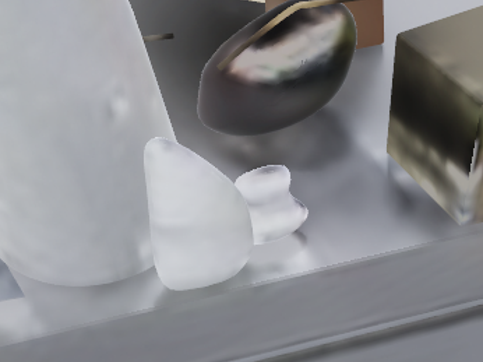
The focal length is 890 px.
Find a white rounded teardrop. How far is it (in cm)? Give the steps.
Pixel: (198, 193)
Edges: (149, 215), (248, 206)
Size in pixels = √((248 − 149)² + (215 − 206)²) = 99 px
True size ≈ 4.1 cm
Distance from the camera = focal length × true size / size in pixels = 890 × 4.1 / 99 = 36.9 cm
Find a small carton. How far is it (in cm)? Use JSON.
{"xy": [480, 95], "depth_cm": 36.4}
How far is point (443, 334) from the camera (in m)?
0.45
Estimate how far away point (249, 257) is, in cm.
38.6
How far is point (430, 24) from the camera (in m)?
0.40
